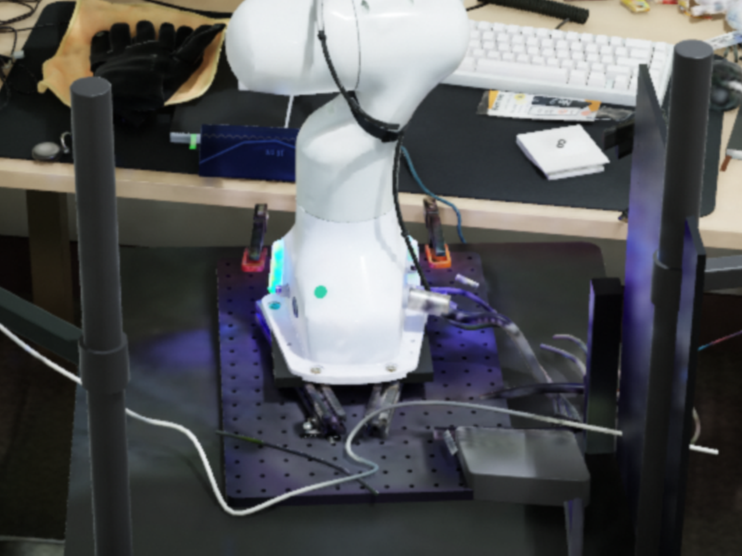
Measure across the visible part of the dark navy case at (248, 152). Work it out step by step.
Actual size: about 6.4 cm
Edge pixels: (247, 179), (250, 125)
Size in the image = sqrt((250 - 247)^2 + (179 - 125)^2) = 54 px
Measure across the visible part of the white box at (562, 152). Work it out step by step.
Actual size: about 8.8 cm
Edge pixels: (529, 158), (598, 146)
Size in the image = sqrt((598 - 529)^2 + (158 - 146)^2) = 70 px
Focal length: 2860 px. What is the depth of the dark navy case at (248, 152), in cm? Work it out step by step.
Depth = focal length * actual size / size in the image = 2860 * 6.4 / 54 = 339.0 cm
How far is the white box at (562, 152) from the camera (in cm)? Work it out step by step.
Depth = focal length * actual size / size in the image = 2860 * 8.8 / 70 = 359.5 cm
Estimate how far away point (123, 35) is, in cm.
365.7
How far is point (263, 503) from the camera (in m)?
2.920
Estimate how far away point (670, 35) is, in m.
3.746
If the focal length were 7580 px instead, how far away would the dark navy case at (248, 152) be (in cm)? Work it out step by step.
Depth = focal length * actual size / size in the image = 7580 * 6.4 / 54 = 898.4 cm
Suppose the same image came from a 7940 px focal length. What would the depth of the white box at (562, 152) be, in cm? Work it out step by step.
Depth = focal length * actual size / size in the image = 7940 * 8.8 / 70 = 998.2 cm
